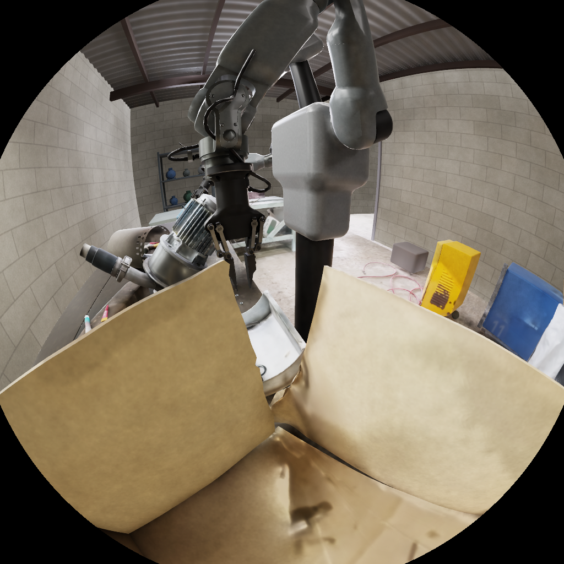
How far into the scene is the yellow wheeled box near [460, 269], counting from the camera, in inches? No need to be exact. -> Roughly 52 inches from the viewpoint.
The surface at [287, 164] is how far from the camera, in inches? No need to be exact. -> 21 inches, roughly.
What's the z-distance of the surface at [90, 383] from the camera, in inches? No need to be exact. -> That's 4 inches.
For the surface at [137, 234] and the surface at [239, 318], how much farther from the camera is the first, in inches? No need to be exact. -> 19 inches, approximately.
